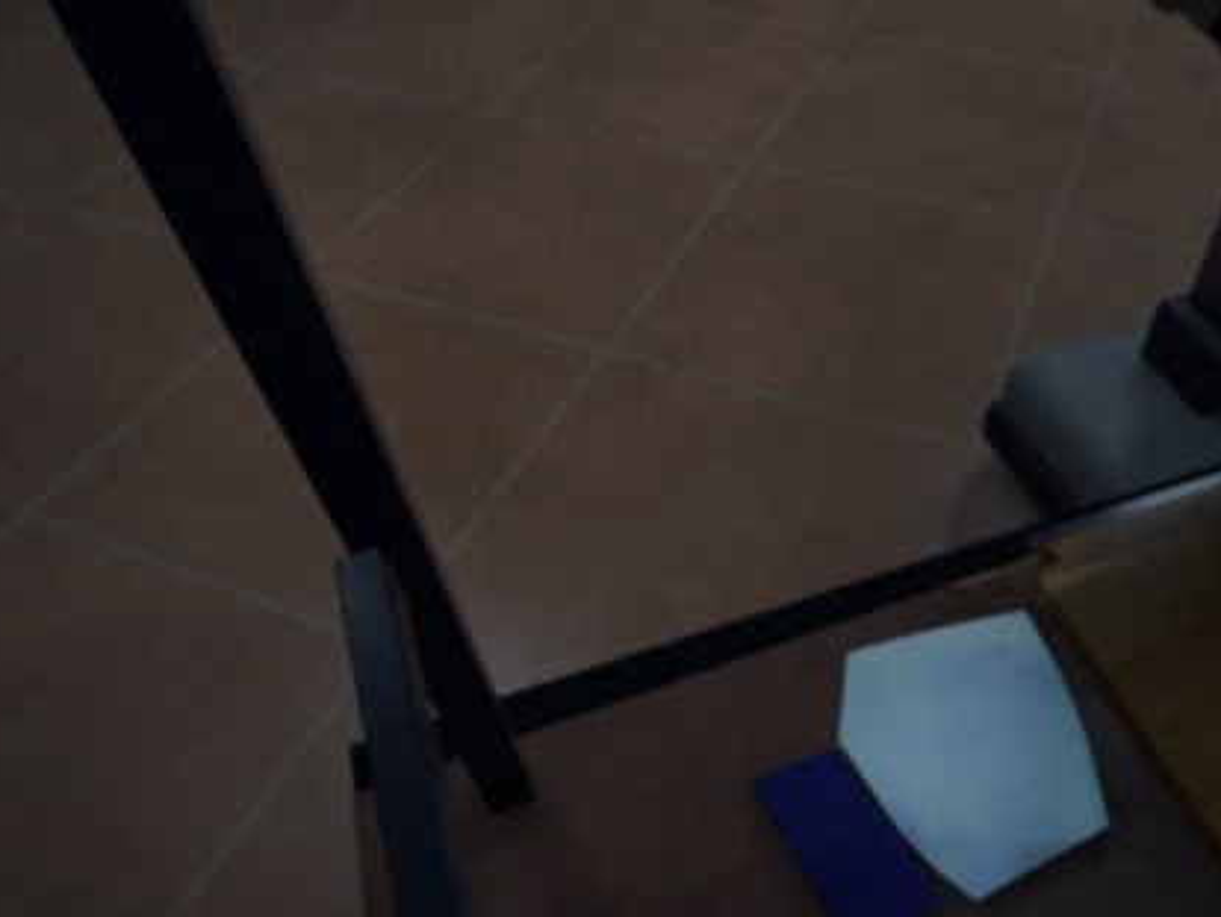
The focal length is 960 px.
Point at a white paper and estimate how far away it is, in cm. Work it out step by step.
Position in the image: (957, 765)
Endpoints: (910, 637), (1037, 866)
Size in pixels = sqrt((1037 - 910)**2 + (866 - 637)**2) = 262 px
Actual size ~ 16.6 cm
Distance from the camera = focal length * actual size / size in pixels = 960 * 16.6 / 262 = 60.8 cm
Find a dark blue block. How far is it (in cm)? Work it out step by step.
Position in the image: (830, 853)
Endpoints: (802, 869), (884, 820)
Size in pixels = sqrt((884 - 802)**2 + (869 - 820)**2) = 96 px
Actual size ~ 5.7 cm
Distance from the camera = focal length * actual size / size in pixels = 960 * 5.7 / 96 = 57.0 cm
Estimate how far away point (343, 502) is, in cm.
37.2
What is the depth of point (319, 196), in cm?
184.8
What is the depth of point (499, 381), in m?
1.499
